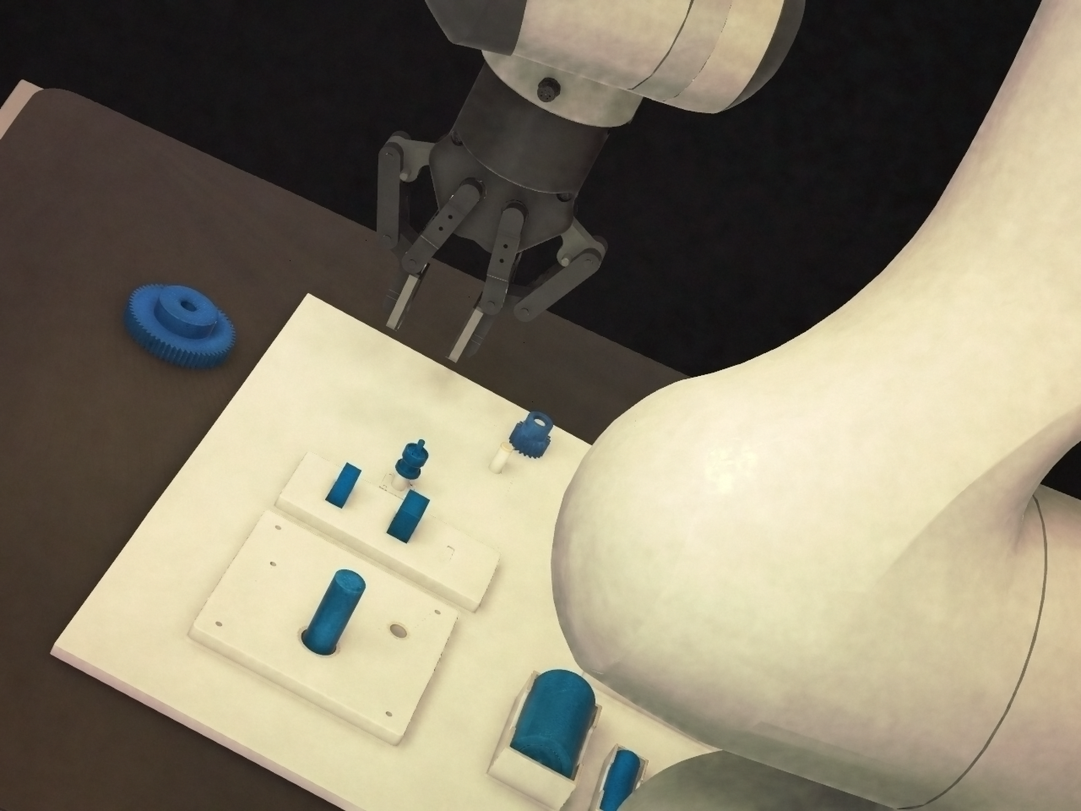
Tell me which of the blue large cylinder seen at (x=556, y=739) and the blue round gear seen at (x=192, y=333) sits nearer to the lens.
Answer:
The blue large cylinder is nearer the lens.
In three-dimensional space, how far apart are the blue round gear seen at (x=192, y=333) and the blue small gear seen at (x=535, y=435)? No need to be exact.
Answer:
About 20 centimeters.
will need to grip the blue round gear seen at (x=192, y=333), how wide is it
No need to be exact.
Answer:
Roughly 6 centimeters.
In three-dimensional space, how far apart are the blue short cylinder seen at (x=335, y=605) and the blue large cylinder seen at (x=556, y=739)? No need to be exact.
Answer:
Looks like 12 centimeters.
